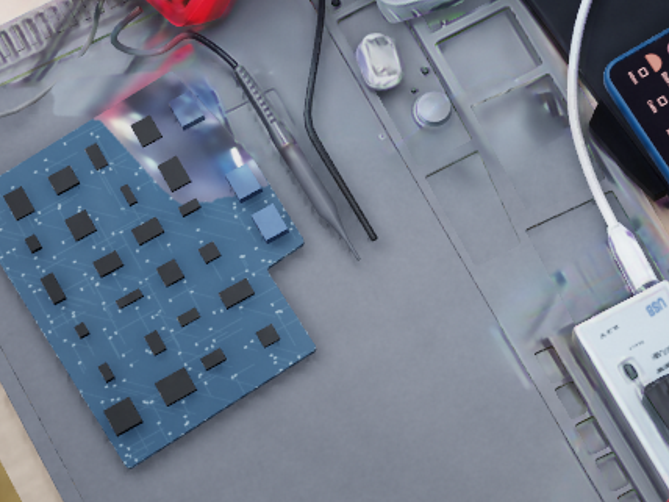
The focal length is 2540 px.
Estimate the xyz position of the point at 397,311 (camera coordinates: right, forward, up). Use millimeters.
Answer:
(29, 1182, -28)

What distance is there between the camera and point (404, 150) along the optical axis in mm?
1204

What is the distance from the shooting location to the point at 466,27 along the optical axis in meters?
1.222

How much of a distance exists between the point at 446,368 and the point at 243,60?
0.183 metres

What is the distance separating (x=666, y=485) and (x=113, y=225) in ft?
0.939

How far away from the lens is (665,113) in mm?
1182

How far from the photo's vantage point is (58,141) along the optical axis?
1.218 m

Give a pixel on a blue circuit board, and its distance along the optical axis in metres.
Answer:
(128,266), 1.195 metres

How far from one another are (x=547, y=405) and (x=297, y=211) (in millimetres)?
151

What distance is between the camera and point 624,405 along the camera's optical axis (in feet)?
3.732

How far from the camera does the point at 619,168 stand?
46.97 inches

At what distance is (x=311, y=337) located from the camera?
118.1cm

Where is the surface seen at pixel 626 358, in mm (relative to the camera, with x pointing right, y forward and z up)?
(131, 1145, -49)

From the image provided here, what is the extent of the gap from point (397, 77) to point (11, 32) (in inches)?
7.41

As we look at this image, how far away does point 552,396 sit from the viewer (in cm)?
116.1
